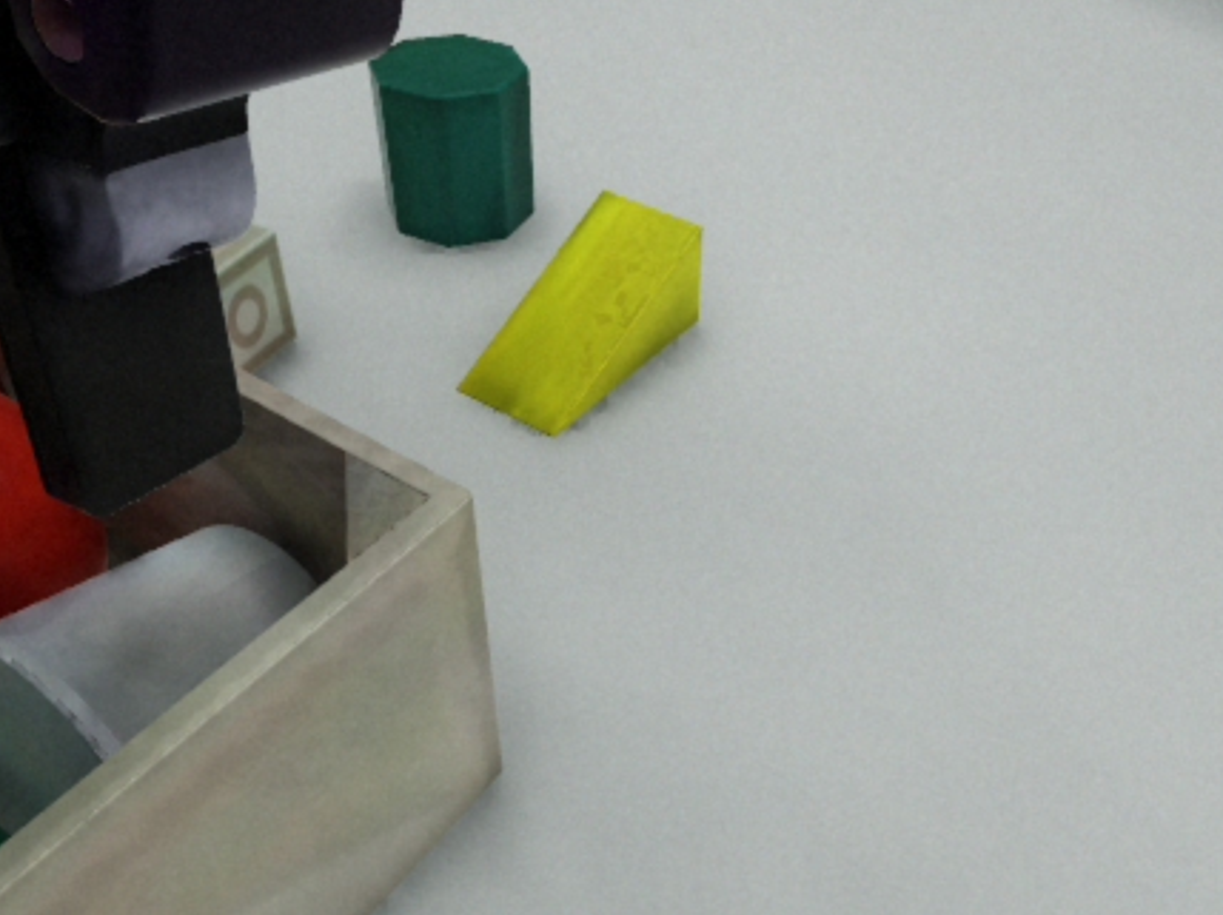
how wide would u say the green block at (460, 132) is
4 centimetres

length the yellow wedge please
6 centimetres

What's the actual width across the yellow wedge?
3 centimetres

